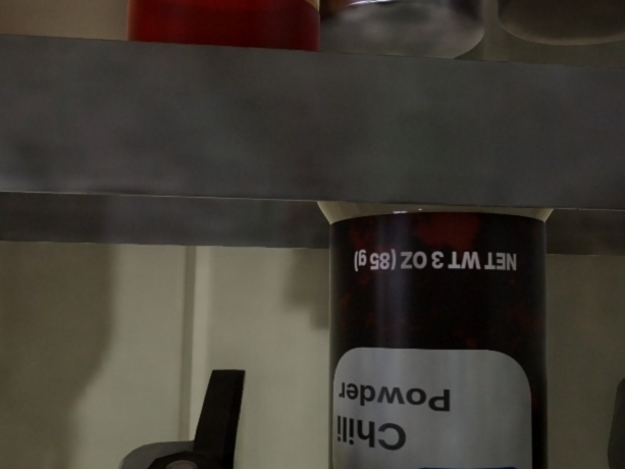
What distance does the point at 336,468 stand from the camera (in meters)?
0.14

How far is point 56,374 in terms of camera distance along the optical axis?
198mm

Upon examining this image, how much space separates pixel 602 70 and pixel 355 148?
4.6cm

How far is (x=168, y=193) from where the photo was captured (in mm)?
120

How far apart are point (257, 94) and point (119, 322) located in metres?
0.10

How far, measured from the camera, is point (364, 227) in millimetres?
138

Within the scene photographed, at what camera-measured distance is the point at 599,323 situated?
22.0cm

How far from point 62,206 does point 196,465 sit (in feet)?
0.36

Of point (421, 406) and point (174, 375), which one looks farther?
point (174, 375)

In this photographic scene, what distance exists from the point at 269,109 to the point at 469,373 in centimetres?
5.6

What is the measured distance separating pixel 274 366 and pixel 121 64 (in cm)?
10.8

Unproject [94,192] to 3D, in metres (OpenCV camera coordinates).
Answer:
(-0.035, -0.007, 0.119)

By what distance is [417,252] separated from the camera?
5.20 inches

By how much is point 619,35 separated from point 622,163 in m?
0.07

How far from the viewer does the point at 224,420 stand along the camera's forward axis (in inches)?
5.11

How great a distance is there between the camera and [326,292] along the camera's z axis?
0.21 metres

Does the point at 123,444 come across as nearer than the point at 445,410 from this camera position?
No

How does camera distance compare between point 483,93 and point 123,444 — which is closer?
point 483,93

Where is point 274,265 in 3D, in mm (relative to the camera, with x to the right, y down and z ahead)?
(-11, 9, 209)

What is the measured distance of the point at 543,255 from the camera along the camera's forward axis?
0.14m

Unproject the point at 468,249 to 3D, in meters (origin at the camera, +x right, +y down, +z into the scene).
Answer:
(0.027, 0.003, 0.131)
